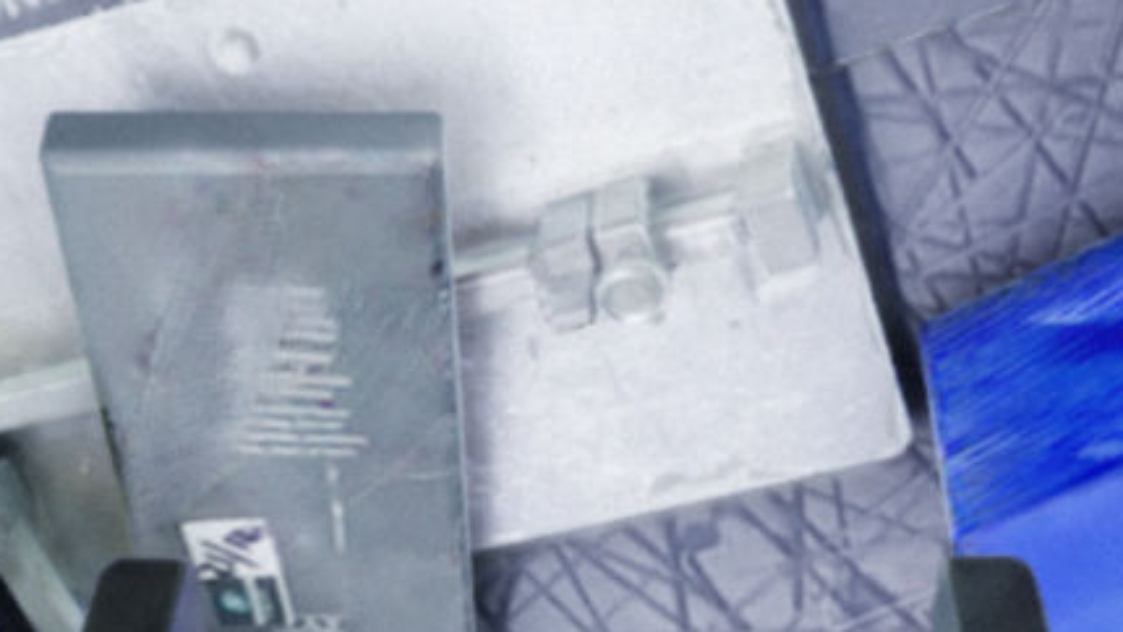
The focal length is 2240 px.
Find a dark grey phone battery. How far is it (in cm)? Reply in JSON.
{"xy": [215, 369], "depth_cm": 25.0}
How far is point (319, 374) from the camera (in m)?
0.251
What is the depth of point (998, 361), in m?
0.254
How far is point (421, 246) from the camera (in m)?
0.238
